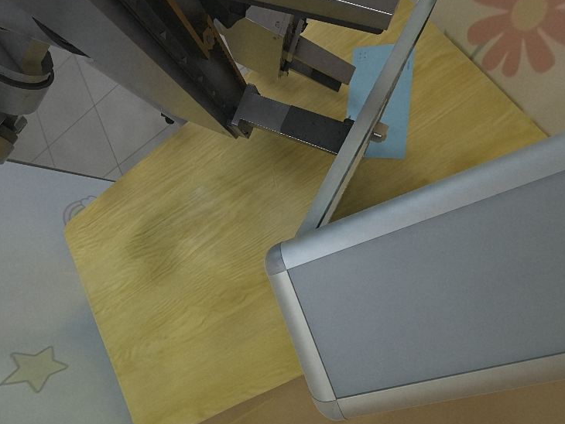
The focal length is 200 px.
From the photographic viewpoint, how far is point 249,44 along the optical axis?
26.7cm

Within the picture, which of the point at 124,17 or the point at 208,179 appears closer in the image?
the point at 124,17

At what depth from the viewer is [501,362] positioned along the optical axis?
84mm

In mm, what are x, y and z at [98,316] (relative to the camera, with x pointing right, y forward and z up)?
(-473, 505, -267)

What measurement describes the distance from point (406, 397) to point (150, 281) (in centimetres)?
54.2

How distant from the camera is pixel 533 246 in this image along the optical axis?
85mm

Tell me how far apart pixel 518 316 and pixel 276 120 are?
0.174 m

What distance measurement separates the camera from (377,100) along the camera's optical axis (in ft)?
0.394

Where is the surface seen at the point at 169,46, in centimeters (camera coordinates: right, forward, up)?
(-5.7, 9.9, 8.3)

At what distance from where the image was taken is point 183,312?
17.58 inches

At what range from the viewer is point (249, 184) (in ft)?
1.408

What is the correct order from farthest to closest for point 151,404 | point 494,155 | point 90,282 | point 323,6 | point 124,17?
1. point 90,282
2. point 151,404
3. point 494,155
4. point 124,17
5. point 323,6

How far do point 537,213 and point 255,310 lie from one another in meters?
0.413

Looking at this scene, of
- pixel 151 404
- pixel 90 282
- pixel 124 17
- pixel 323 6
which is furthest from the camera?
pixel 90 282

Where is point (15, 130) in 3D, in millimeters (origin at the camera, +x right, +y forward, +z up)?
(-482, 355, 147)

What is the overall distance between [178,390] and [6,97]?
0.588 m

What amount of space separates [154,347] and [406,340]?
0.571 meters

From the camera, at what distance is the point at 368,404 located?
0.094 m

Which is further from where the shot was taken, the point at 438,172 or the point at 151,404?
the point at 151,404

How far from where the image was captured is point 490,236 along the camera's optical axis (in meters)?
0.088

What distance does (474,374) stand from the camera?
0.280 ft

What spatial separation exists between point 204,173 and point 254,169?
123 mm

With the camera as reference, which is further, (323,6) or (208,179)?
(208,179)
